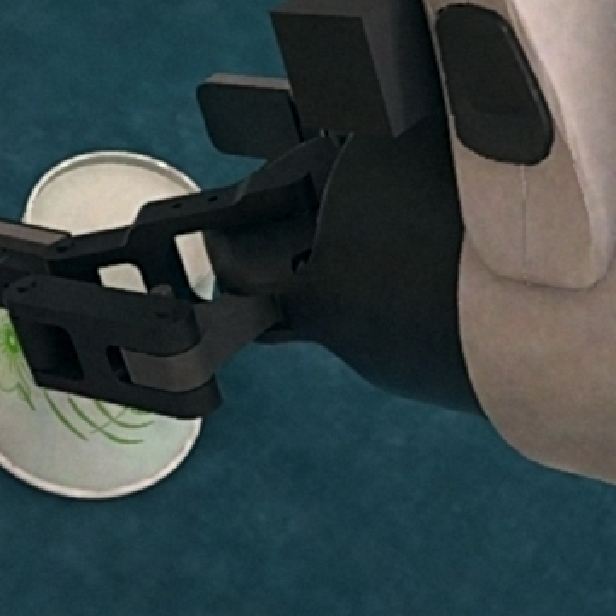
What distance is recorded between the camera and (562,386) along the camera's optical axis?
0.39 meters

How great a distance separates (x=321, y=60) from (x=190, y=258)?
16.6 cm

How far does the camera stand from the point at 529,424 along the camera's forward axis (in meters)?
0.41

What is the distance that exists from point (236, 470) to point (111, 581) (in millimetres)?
55

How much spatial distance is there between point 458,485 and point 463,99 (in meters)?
0.25

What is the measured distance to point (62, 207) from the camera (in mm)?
550

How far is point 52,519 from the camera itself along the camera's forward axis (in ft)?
1.91

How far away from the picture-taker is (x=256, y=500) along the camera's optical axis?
60.1 cm

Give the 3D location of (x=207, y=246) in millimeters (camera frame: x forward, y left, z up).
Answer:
(478, 24, 14)

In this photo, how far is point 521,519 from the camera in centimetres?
61.8

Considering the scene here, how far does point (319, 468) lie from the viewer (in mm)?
613

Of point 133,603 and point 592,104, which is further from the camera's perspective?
point 133,603

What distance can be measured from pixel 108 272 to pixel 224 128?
58mm

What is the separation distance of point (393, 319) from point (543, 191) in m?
0.06

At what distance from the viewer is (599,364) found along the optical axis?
0.38 m

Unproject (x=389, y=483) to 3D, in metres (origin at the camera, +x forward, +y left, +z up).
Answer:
(0.616, -0.025, -0.053)

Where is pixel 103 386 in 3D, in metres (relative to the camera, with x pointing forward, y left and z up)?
(0.462, 0.047, -0.018)

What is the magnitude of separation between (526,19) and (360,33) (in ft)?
0.10

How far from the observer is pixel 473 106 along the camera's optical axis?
15.25 inches
